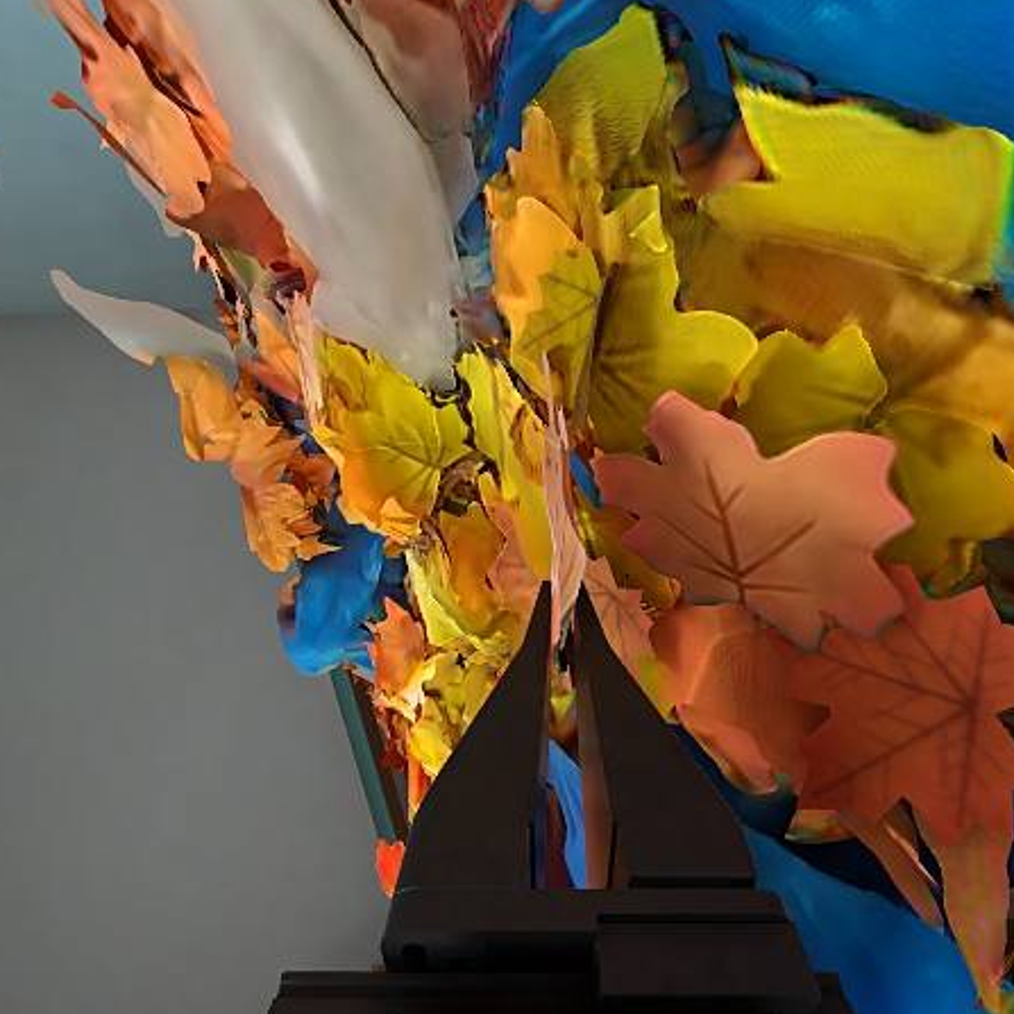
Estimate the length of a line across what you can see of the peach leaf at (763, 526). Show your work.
True span: about 9.5 cm
Opposite edges: (580, 487), (879, 552)
Span in pixels = sqrt((879 - 580)^2 + (552 - 487)^2) = 306 px
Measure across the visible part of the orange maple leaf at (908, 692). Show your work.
True span: about 5.5 cm
Opposite edges: (873, 823), (934, 601)
Span in pixels = sqrt((934 - 873)^2 + (823 - 601)^2) = 230 px
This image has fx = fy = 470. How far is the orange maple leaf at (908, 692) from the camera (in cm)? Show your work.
Depth = focal length * true span / span in pixels = 470 * 5.5 / 230 = 11.2 cm
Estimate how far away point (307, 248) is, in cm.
19.2
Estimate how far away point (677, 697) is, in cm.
20.6
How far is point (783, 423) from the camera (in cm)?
15.6
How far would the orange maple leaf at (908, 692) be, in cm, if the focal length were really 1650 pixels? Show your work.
Depth = focal length * true span / span in pixels = 1650 * 5.5 / 230 = 39.5 cm
